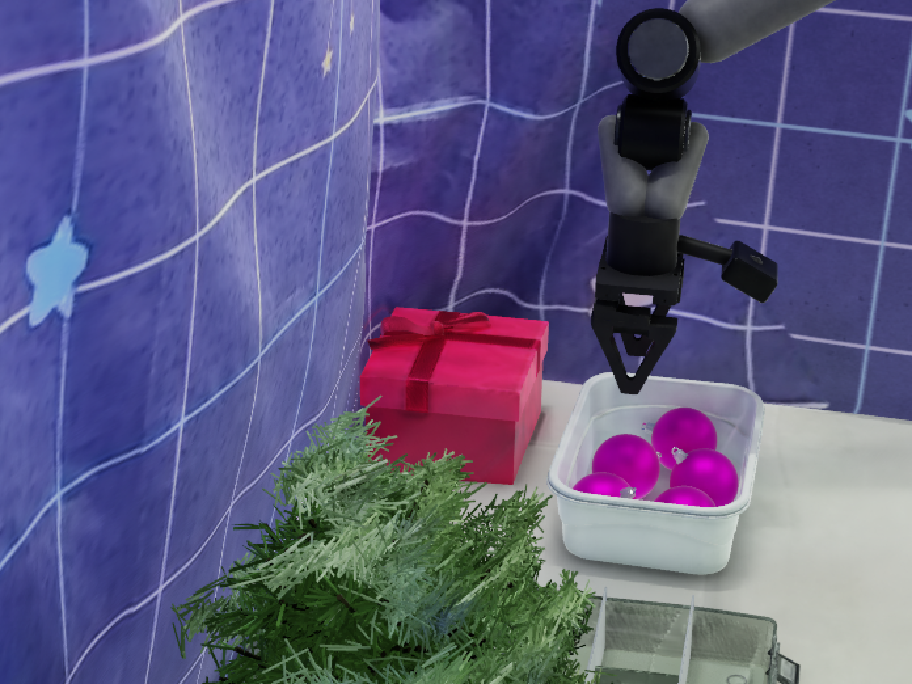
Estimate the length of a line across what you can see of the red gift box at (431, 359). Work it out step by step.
Real size ~ 15.1 cm
Endpoints: (370, 354), (539, 370)
Size in pixels = sqrt((539 - 370)**2 + (370 - 354)**2) = 170 px
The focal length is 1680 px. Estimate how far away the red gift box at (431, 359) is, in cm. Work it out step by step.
Depth = focal length * real size / size in pixels = 1680 * 15.1 / 170 = 149.2 cm
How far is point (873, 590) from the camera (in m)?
1.351
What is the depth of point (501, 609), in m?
0.722
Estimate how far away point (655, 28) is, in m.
1.264
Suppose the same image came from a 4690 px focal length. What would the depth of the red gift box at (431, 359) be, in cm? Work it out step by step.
Depth = focal length * real size / size in pixels = 4690 * 15.1 / 170 = 416.6 cm
